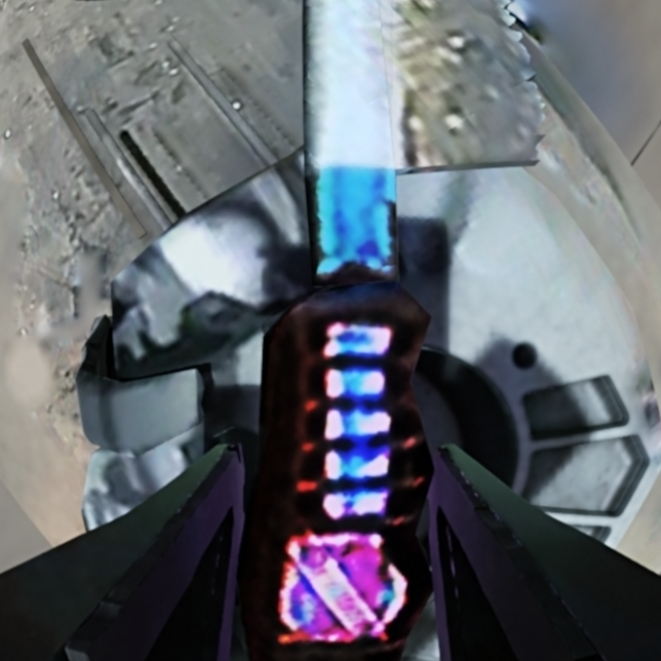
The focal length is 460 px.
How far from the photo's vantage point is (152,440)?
0.14 metres

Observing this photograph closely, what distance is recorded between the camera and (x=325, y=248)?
0.09 metres

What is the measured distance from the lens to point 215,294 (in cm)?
15.9

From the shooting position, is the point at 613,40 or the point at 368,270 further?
the point at 613,40

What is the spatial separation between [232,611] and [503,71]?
142 mm

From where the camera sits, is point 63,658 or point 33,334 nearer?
point 63,658

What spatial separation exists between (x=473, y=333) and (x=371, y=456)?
0.09 m

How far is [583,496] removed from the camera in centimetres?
16.7

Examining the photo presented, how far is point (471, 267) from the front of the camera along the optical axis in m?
0.16

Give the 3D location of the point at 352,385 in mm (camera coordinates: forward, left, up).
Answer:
(89, -4, -11)

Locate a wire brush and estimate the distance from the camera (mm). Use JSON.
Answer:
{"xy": [339, 592], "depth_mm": 86}

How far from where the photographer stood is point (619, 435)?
0.16 metres

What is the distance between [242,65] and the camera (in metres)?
0.26

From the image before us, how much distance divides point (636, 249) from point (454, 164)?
0.25m

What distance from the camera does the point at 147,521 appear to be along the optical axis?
5.9 cm

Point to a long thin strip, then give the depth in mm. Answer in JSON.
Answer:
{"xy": [50, 87], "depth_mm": 255}

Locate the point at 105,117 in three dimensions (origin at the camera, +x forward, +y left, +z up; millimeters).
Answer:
(259, 150, 138)

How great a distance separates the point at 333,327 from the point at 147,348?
98mm

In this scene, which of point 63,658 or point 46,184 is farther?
point 46,184
